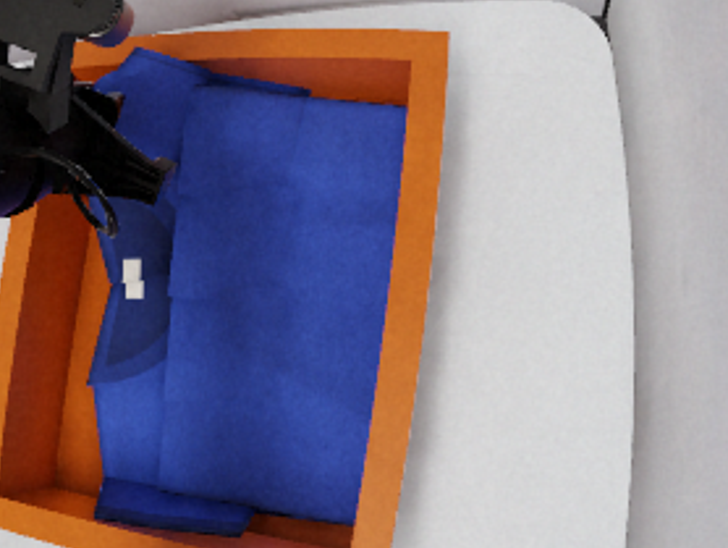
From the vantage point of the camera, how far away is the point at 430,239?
40.8 centimetres

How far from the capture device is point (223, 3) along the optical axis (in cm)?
52.8

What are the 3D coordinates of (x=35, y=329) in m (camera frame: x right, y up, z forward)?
(-0.228, -0.034, 0.461)

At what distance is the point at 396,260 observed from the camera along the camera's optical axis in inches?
16.08

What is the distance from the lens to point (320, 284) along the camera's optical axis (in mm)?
478

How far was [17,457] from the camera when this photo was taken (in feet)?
1.455

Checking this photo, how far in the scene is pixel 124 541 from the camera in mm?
400

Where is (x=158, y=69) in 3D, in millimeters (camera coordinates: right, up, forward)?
(-128, 136, 443)

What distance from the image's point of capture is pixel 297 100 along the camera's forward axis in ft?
1.573

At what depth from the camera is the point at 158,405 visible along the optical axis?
0.483m

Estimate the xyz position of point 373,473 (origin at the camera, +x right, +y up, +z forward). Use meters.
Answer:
(0.006, -0.109, 0.387)

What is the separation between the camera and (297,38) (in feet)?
1.465
